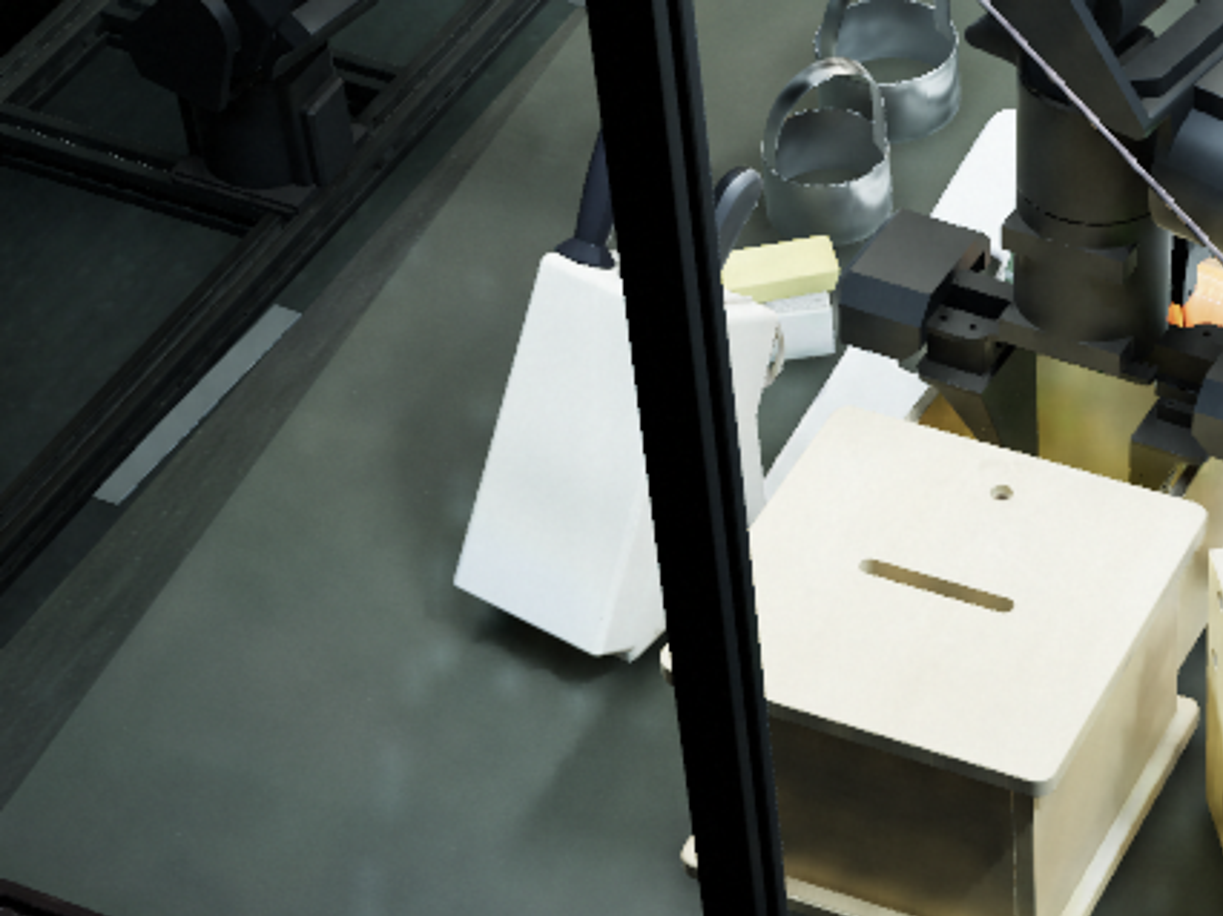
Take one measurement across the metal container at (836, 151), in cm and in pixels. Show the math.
Real size ≈ 5.8 cm
Edges: (761, 156), (889, 148)
Size in pixels = √((889 − 761)² + (156 − 148)²) = 128 px
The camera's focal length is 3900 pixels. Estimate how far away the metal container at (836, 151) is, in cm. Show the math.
Depth = focal length × real size ÷ size in pixels = 3900 × 5.8 ÷ 128 = 176.7 cm
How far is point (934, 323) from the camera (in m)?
1.437
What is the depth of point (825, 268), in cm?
162.3
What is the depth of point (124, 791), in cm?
147.8
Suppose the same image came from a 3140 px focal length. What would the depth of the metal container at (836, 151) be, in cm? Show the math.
Depth = focal length × real size ÷ size in pixels = 3140 × 5.8 ÷ 128 = 142.3 cm
